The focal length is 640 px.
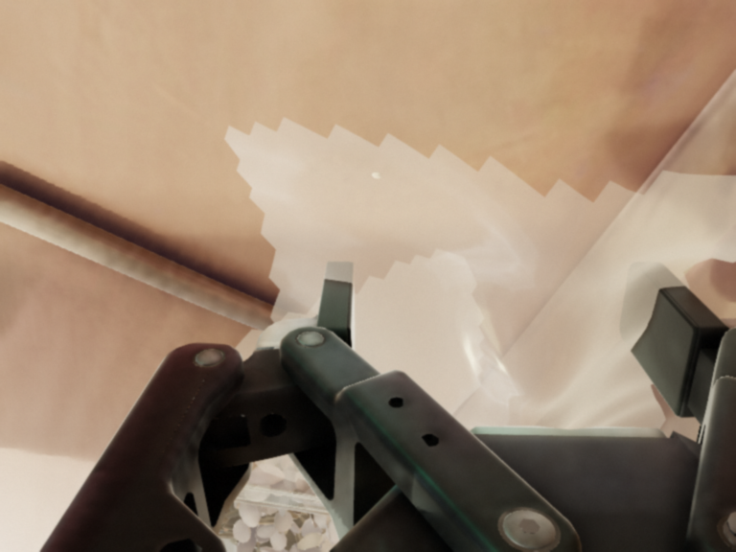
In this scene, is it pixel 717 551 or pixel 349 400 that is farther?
pixel 349 400

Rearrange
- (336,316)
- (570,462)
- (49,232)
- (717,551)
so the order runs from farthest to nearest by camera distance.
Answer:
1. (49,232)
2. (336,316)
3. (570,462)
4. (717,551)

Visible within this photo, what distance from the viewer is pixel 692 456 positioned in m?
0.093

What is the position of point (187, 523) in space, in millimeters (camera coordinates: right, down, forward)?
(-22, 30, 78)

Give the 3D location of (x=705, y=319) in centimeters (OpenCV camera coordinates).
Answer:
(6.9, 0.9, 13.1)

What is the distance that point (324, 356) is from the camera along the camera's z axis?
11.4 centimetres

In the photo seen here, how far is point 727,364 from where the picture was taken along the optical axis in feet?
0.364

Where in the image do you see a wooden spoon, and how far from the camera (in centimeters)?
[57, 222], 22.5 centimeters

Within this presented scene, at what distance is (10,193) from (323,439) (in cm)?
16.1

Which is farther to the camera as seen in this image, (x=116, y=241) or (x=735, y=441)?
(x=116, y=241)

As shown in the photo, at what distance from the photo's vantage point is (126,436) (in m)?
0.094

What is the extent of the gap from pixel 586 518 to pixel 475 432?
0.022 m

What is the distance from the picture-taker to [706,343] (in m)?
0.128

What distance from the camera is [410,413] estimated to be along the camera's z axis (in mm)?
91

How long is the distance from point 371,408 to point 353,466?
0.040 feet

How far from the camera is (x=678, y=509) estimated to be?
0.083m

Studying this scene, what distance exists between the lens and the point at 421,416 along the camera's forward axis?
0.091 m

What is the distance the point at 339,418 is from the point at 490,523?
0.033 meters
